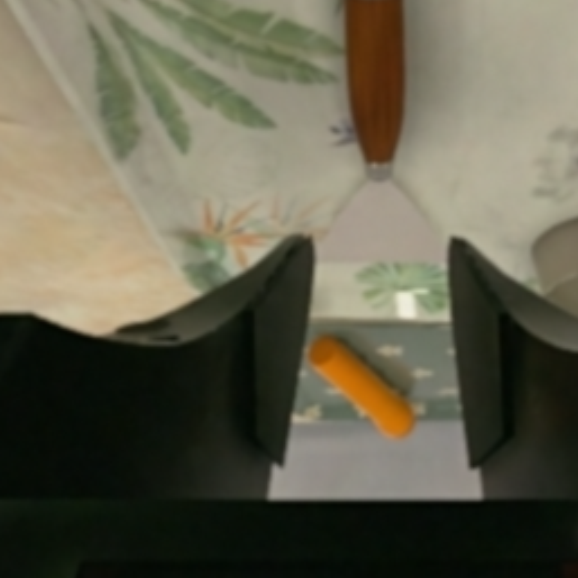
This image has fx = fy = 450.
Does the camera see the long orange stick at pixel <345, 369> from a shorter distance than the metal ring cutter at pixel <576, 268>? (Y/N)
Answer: N
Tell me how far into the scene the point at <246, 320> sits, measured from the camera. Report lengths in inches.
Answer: The camera is 3.6 inches from the point at <246, 320>.
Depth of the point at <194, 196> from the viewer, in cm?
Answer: Roughly 26.7 centimetres.
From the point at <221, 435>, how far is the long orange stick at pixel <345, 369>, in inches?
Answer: 13.6 inches or so.
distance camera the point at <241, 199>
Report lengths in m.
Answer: It's roughly 0.262 metres from the lens.
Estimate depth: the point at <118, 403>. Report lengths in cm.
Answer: Somewhere near 5.5 centimetres.
